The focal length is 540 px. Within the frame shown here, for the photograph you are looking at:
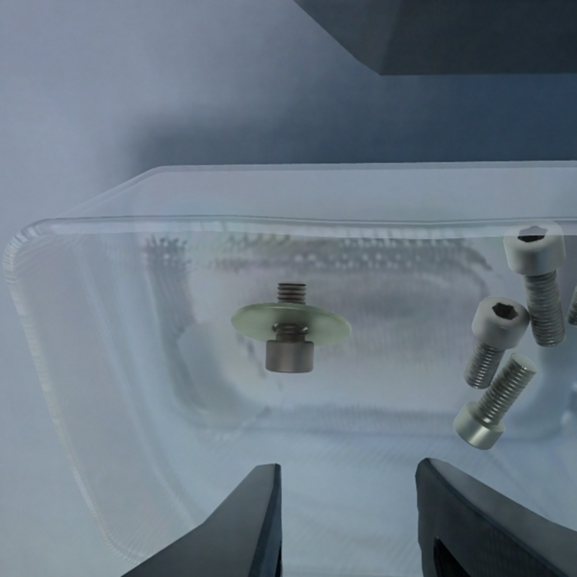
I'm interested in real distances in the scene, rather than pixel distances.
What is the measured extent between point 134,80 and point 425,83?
0.068m

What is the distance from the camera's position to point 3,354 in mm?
180

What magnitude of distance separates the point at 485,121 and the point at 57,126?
0.345ft

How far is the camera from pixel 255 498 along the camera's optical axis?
80 mm

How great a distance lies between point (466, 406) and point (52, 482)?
0.162 meters

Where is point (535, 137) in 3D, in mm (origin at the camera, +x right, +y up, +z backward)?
(58, 35, -126)

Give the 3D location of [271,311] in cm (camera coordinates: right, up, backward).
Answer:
(-0.4, -0.6, -13.3)

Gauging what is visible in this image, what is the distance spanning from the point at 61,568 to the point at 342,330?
196 millimetres

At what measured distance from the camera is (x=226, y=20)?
0.120 m

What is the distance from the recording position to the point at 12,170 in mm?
144

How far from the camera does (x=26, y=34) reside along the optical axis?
0.126 metres

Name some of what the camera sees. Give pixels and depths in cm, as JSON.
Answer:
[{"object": "short bolt", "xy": [496, 321], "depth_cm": 13.6}, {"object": "washer", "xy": [249, 318], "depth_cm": 13.9}]

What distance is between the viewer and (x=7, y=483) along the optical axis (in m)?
0.216

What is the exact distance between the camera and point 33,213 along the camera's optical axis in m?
0.150

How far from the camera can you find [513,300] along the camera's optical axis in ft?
0.469
